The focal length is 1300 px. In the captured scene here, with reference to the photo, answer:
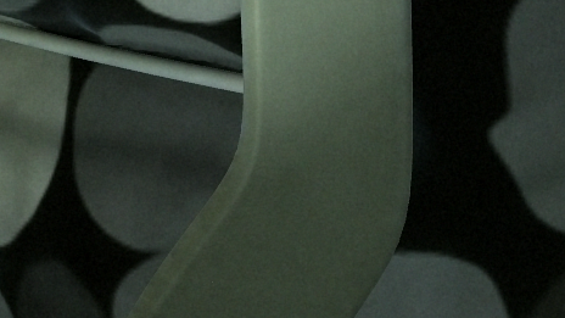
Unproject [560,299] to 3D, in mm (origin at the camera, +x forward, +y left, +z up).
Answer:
(324, -68, -34)

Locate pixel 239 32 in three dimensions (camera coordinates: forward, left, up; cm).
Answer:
(36.4, 1.2, 3.5)

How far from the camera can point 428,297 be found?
0.341 m

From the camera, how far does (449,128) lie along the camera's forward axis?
326 millimetres

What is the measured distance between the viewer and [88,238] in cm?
41.5

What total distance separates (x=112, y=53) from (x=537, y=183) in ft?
0.509

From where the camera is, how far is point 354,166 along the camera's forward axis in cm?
10.2

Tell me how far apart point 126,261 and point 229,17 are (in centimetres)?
9.3

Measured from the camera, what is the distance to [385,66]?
98 mm

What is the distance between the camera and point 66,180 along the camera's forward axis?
1.374 ft

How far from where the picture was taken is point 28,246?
43.3cm

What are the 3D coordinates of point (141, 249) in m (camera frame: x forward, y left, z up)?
(0.405, 0.044, -0.028)

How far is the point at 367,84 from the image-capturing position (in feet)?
0.324

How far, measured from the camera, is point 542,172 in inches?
12.41
